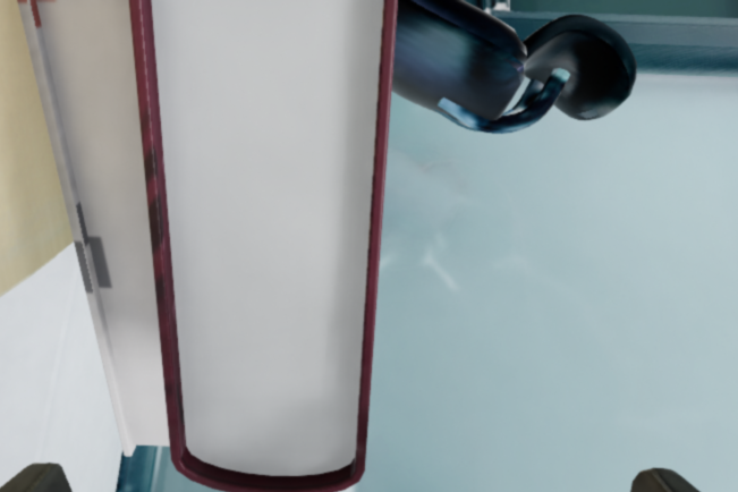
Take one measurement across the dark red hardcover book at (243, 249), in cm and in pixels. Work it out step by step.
True span ≈ 4.1 cm
Endpoints: (152, 249), (380, 249)
Span in the image = 380 − 152 = 228 px
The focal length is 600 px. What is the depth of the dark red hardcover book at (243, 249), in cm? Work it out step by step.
Depth = focal length × true span ÷ span in the image = 600 × 4.1 ÷ 228 = 10.8 cm
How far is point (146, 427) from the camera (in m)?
0.21
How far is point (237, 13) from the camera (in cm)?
9.7
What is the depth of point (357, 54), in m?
0.10
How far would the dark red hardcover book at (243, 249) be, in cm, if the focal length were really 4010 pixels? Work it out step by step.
Depth = focal length × true span ÷ span in the image = 4010 × 4.1 ÷ 228 = 72.1 cm
